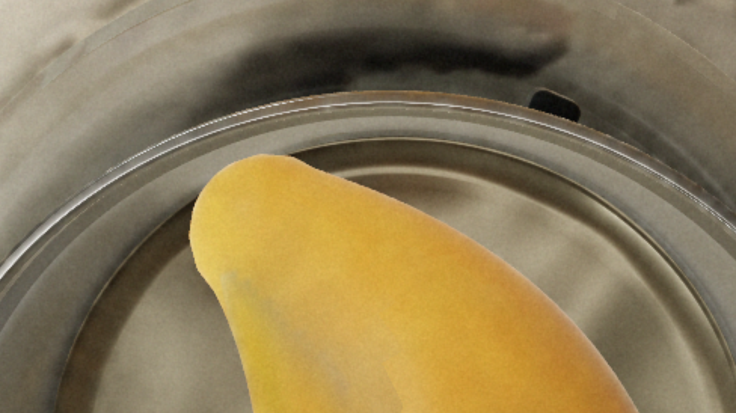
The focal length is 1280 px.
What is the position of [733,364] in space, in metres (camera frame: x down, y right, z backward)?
(0.017, 0.040, -0.140)

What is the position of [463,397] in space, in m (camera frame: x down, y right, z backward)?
(0.011, 0.006, -0.075)

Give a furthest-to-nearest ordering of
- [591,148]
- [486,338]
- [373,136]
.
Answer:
[373,136] > [591,148] > [486,338]

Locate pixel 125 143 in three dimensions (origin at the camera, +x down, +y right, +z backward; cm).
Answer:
(-0.8, -3.0, -15.8)

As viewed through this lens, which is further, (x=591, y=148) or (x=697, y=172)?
(x=697, y=172)

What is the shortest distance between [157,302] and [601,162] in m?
0.054

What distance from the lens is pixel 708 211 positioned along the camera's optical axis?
0.361 feet

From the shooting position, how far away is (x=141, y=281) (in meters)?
0.142

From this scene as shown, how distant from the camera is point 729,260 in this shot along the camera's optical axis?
12.0 cm

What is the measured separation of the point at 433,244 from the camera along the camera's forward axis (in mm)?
83

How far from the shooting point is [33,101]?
15.6 centimetres

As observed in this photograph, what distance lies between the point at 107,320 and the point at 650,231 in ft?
0.199

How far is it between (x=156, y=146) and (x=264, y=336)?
3.3cm

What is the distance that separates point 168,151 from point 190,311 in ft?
0.118

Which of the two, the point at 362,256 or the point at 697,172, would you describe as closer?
the point at 362,256

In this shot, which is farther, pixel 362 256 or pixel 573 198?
pixel 573 198

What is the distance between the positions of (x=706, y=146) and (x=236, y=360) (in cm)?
6.1

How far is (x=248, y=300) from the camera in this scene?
0.281 feet

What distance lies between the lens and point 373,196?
88mm

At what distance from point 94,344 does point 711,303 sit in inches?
2.69

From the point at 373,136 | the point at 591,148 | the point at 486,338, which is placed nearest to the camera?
the point at 486,338

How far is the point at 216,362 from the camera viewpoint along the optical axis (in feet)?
0.472

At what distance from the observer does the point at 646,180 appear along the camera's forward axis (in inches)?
4.56
